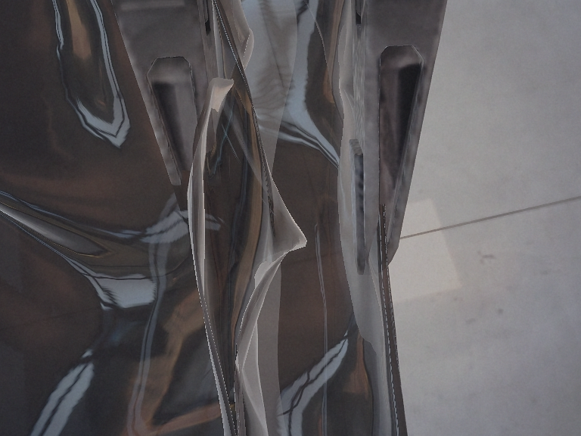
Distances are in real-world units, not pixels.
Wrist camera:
- Kindly provide the distance between pixel <559, 375> and pixel <489, 295>.
- 8.1 cm
- How much distance lies between pixel <437, 14> and pixel <372, 174>, point to point?
- 3.4 cm
- Which sits further from the lens, pixel <489, 295> or pixel <437, 14>?
- pixel <489, 295>
- Estimate how far from the lens pixel <432, 382> is.
- 49.2 cm
- Pixel <559, 375> or pixel <372, 174>: which one is nearer the camera?
- pixel <372, 174>
- Judging from the image, how far is pixel <432, 382> from pixel <405, 131>?
- 40.0 cm
- Between pixel <405, 131> and pixel <448, 421>, which is further from where the shot was taken?
- pixel <448, 421>
